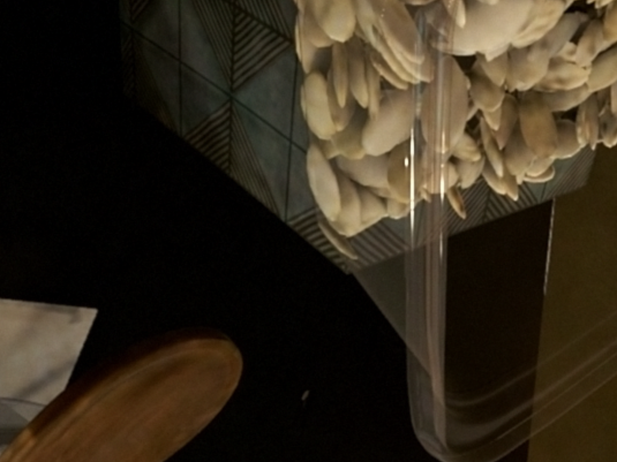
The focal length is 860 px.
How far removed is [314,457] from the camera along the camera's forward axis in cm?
53.0

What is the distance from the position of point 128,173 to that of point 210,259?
0.065 m

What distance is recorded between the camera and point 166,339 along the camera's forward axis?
0.809ft

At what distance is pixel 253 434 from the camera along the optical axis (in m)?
0.478

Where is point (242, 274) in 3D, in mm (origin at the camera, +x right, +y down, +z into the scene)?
(-30, 21, 410)

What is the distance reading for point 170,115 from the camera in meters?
0.300

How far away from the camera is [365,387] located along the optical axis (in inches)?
20.69

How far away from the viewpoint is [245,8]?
247 millimetres

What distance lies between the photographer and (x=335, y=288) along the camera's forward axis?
1.503 ft

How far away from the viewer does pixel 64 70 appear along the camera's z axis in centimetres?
30.7

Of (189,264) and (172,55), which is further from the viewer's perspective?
(189,264)

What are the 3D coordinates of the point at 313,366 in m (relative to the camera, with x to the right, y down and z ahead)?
(0.003, 0.076, 0.481)

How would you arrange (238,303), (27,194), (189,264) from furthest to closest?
(238,303), (189,264), (27,194)

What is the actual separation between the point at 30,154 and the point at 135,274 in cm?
7.5

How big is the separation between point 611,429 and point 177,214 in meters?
0.412

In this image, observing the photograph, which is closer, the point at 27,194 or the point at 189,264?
the point at 27,194

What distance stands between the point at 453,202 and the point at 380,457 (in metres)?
0.394
